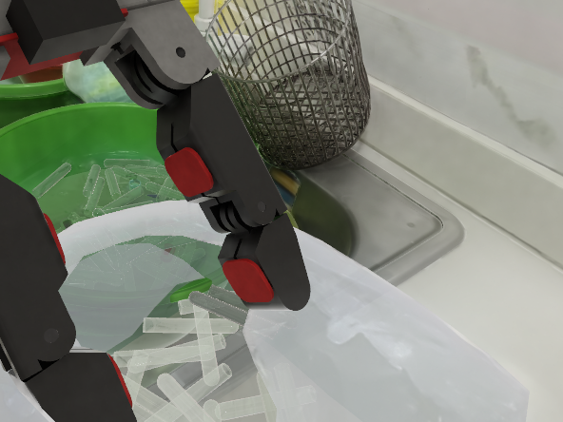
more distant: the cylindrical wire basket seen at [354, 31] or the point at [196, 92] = The cylindrical wire basket seen at [354, 31].
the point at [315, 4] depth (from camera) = 21.8 in.
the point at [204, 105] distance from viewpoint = 10.3 in.
